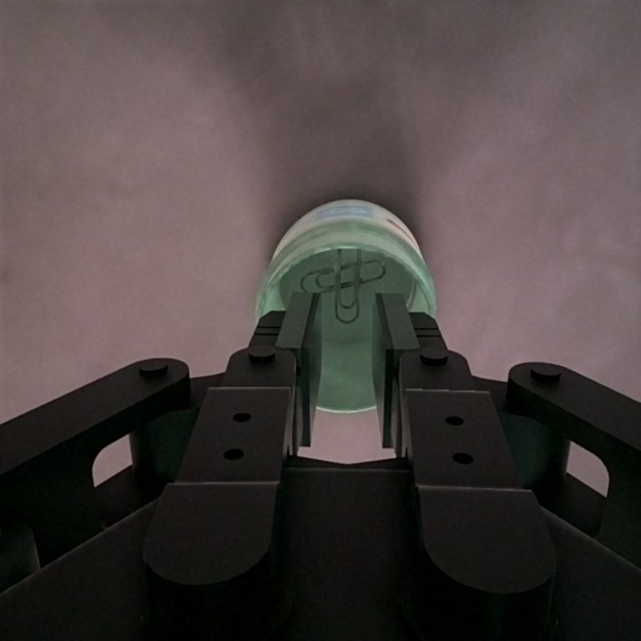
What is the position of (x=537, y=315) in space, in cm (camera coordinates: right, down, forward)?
(7.0, -0.2, 20.9)

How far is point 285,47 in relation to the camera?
0.183m

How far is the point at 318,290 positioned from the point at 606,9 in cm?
11.2

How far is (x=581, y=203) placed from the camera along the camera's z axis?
0.196 meters

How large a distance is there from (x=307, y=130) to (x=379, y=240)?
0.163ft

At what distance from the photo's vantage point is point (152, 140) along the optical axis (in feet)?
0.636

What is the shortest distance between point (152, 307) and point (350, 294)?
6.5cm

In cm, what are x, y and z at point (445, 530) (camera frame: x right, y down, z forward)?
(1.2, 2.0, 6.2)

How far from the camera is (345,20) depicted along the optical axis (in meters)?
0.180

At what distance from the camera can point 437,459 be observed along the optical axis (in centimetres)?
7.8

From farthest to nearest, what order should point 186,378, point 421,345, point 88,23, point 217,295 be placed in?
point 217,295 > point 88,23 > point 421,345 > point 186,378

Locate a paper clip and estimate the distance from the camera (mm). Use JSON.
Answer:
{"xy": [357, 272], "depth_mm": 199}

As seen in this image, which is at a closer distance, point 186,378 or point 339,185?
point 186,378

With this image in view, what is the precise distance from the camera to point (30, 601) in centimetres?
6.5

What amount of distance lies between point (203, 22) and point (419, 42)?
61 millimetres

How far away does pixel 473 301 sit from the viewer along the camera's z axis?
0.208 metres

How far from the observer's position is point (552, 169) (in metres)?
0.192

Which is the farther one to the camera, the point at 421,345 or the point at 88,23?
the point at 88,23
